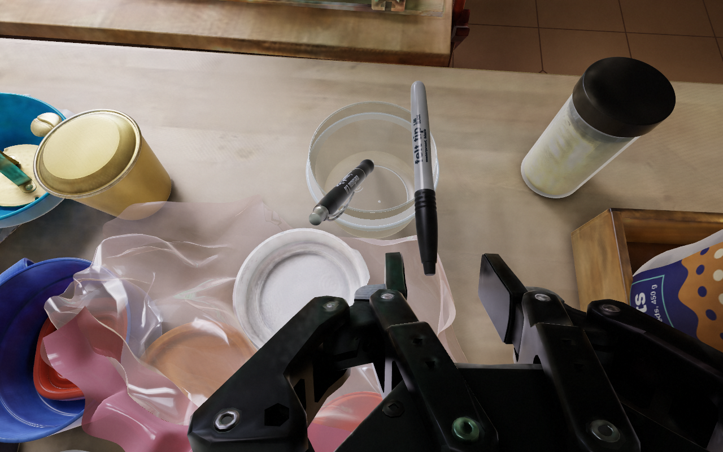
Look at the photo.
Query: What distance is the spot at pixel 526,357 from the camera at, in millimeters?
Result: About 110 millimeters from the camera.
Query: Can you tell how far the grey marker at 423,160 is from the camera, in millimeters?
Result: Its depth is about 231 millimeters.
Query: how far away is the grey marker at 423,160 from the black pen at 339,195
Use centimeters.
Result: Estimated: 5.9 centimeters.
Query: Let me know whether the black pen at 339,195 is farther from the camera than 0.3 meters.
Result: no
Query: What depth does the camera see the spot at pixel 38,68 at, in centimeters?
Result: It's 37.4 centimeters away.
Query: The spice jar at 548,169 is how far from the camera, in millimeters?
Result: The camera is 278 millimeters from the spice jar at 548,169.
